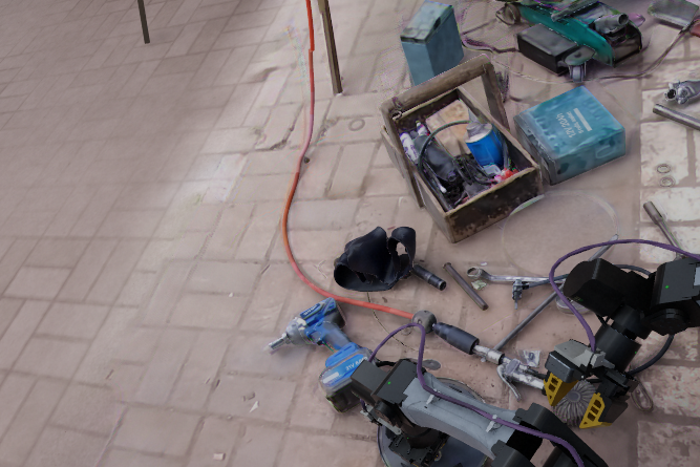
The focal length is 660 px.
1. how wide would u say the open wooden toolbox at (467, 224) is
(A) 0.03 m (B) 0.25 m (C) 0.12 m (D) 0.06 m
B
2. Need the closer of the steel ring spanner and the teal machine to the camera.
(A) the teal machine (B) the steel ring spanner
B
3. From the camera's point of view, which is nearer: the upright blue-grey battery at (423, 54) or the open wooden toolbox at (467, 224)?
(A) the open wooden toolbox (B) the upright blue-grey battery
A
